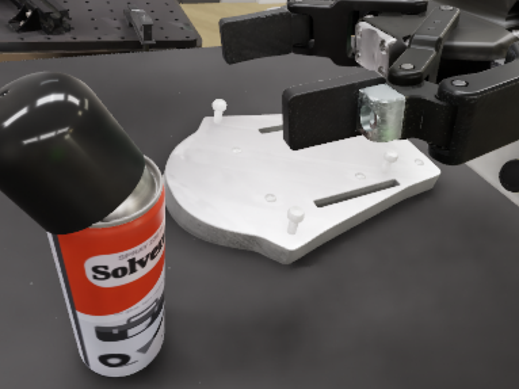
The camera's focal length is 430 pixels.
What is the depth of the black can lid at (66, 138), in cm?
15.8
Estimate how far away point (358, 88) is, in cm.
14.8
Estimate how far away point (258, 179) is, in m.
0.393
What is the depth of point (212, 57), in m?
0.594
